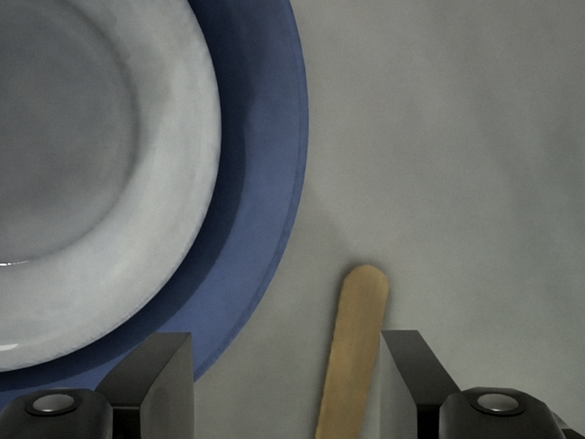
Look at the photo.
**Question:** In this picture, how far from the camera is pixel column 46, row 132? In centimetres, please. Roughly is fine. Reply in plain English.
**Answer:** Pixel column 46, row 132 is at a depth of 20 cm.

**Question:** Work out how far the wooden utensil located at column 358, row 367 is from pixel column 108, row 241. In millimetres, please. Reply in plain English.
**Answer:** Going straight from the wooden utensil located at column 358, row 367 to pixel column 108, row 241 covers 99 mm.

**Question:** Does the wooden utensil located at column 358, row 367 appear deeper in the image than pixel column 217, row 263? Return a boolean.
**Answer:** True

